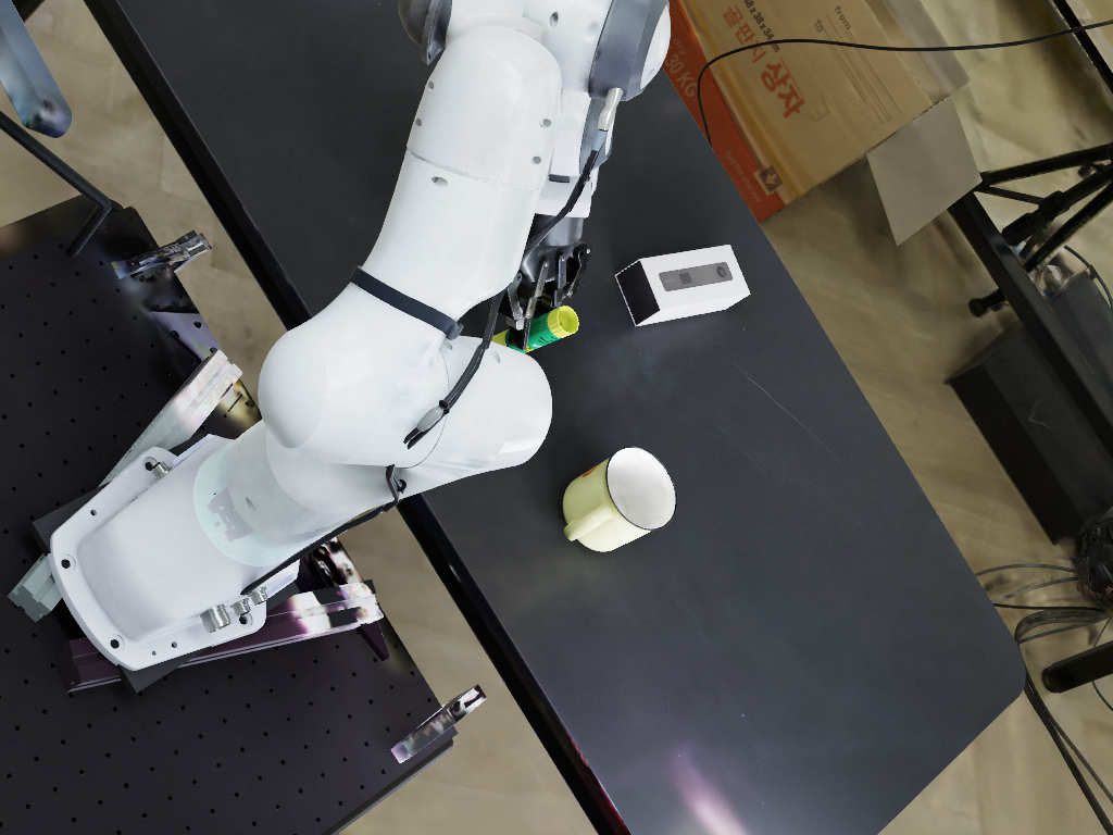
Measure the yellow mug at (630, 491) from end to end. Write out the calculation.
Physical size ≈ 12.1 cm
Edge pixels: (565, 520), (670, 475)
Size in pixels = √((670 − 565)² + (520 − 475)²) = 114 px
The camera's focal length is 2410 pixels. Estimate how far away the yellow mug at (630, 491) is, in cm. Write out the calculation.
Distance from the camera = focal length × physical size ÷ size in pixels = 2410 × 12.1 ÷ 114 = 255.8 cm
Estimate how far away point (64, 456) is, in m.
2.134
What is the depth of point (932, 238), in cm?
435.7
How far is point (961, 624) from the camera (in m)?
2.891
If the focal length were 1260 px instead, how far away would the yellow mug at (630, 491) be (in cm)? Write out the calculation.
Distance from the camera = focal length × physical size ÷ size in pixels = 1260 × 12.1 ÷ 114 = 133.7 cm
